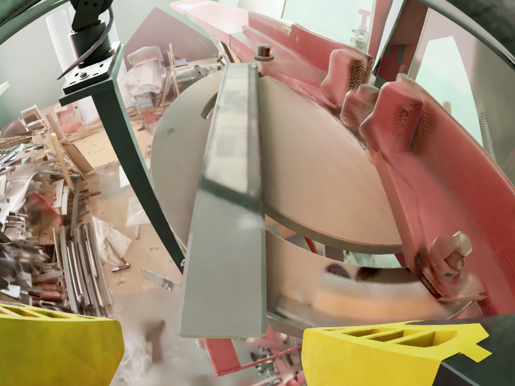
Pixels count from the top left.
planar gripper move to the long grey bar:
right 1 cm; up 3 cm
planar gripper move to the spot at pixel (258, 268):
right 2 cm; up 2 cm
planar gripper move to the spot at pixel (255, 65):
right 2 cm; up 20 cm
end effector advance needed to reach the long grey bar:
3 cm
